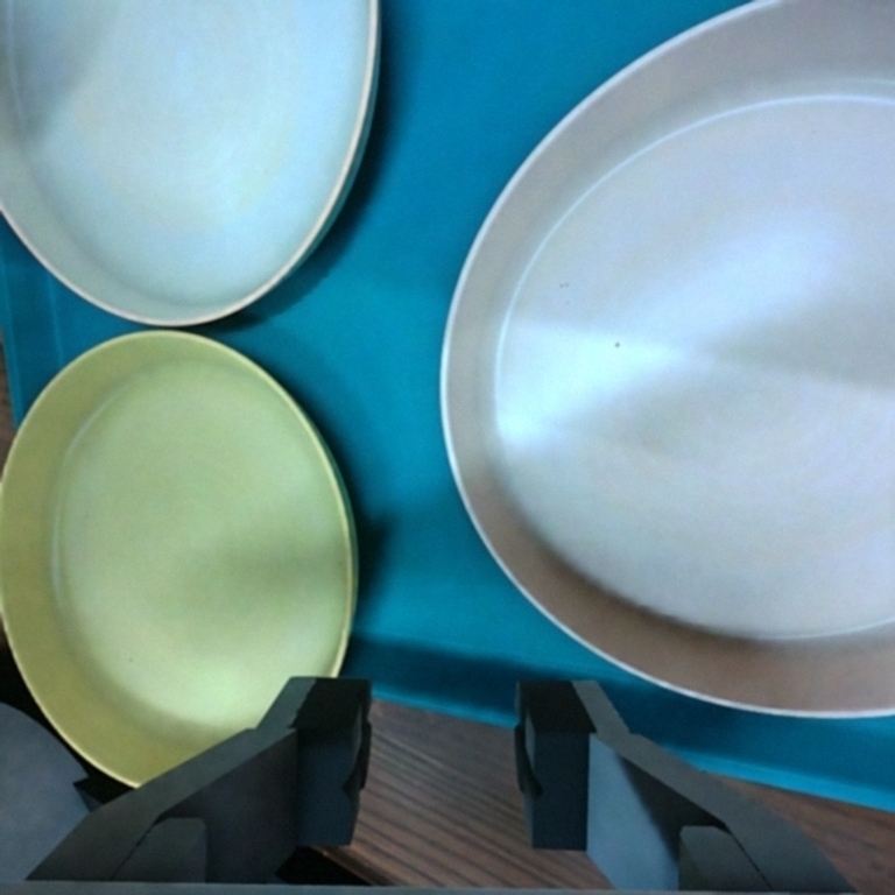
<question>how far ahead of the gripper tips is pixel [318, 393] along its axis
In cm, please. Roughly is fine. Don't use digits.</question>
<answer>Ten centimetres</answer>
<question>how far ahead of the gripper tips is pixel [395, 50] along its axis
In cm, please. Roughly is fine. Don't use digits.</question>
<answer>Seven centimetres</answer>
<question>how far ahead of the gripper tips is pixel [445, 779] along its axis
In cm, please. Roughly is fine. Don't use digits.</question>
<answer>Eleven centimetres</answer>
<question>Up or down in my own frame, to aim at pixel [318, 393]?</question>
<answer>Up</answer>
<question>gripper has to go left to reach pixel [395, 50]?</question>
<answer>Yes</answer>
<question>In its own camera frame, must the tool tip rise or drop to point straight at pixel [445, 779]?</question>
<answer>Down</answer>
